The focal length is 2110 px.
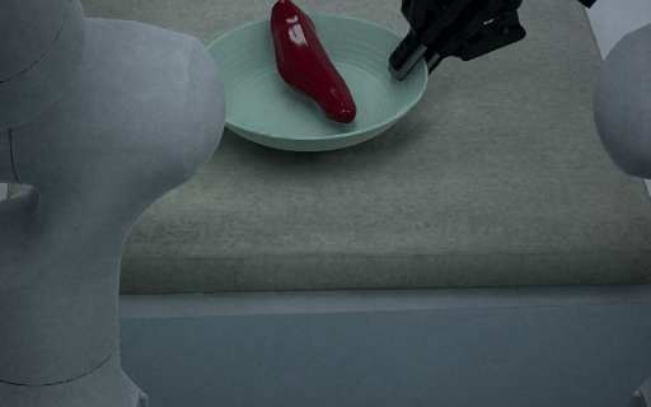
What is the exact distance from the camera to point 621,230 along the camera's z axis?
5.444ft

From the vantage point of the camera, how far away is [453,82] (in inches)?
72.01

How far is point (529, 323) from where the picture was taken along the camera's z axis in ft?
9.419

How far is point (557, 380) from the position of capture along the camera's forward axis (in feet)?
9.087

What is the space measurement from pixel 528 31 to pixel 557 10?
2.07 inches

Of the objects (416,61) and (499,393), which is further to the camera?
(499,393)

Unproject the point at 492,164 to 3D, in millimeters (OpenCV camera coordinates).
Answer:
(136, -32, 1721)

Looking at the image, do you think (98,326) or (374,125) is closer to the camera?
(98,326)

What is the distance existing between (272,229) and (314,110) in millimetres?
138

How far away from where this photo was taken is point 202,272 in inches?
64.12

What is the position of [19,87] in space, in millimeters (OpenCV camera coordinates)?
(-171, -65, 1182)

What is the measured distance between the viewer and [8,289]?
138.4 cm

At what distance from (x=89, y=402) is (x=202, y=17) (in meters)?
0.557

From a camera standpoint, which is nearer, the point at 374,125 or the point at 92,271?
the point at 92,271

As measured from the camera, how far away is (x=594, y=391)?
275.4cm

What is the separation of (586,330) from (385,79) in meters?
1.171

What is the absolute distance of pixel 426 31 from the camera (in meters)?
1.727
